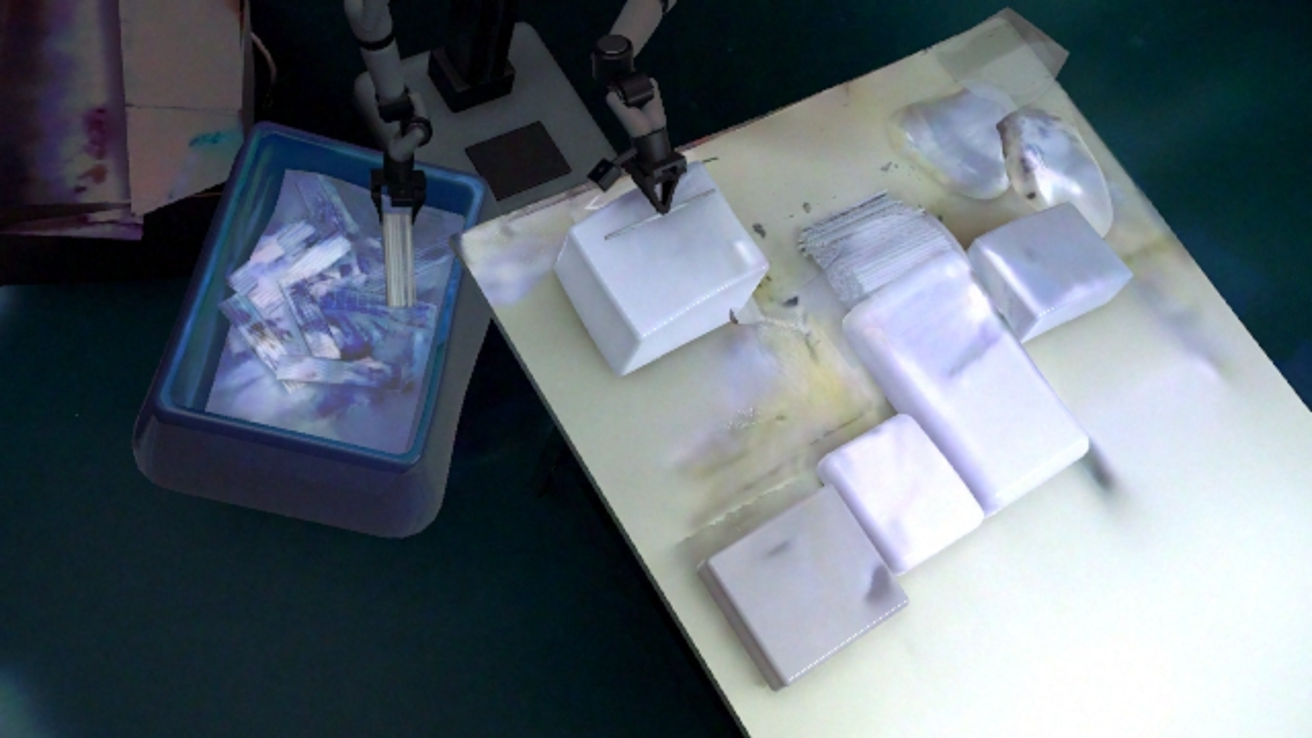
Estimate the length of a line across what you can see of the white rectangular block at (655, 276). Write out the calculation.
Physical size: about 30.4 cm
Opposite edges: (580, 317), (743, 229)
Apparent size = sqrt((743 - 580)^2 + (317 - 229)^2) = 185 px
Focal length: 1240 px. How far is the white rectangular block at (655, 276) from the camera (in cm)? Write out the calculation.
Distance = focal length * physical size / apparent size = 1240 * 30.4 / 185 = 203.8 cm
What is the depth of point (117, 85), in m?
2.520
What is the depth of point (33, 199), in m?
2.405
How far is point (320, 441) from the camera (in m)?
2.169
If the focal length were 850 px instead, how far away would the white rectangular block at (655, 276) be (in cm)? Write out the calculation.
Distance = focal length * physical size / apparent size = 850 * 30.4 / 185 = 139.7 cm
